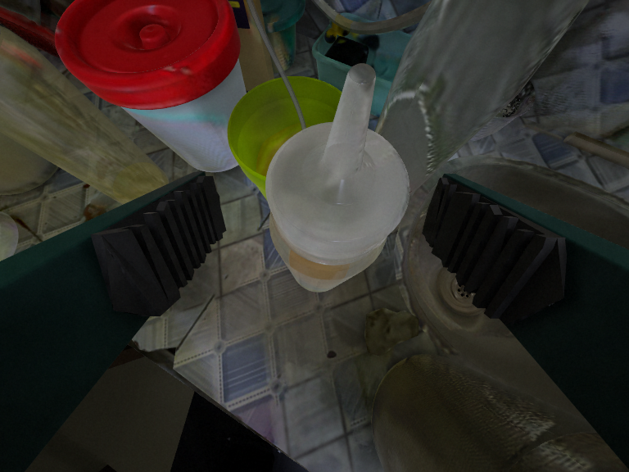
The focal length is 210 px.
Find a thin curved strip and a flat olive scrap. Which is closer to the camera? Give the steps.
Thin curved strip: pixel (327, 10), depth ≈ 31.0 cm
Flat olive scrap: pixel (391, 327), depth ≈ 26.5 cm
Depths: 26.5 < 31.0
Closer to the camera: flat olive scrap
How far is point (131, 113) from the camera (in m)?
0.220
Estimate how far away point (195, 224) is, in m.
0.064
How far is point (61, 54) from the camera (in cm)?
18.2
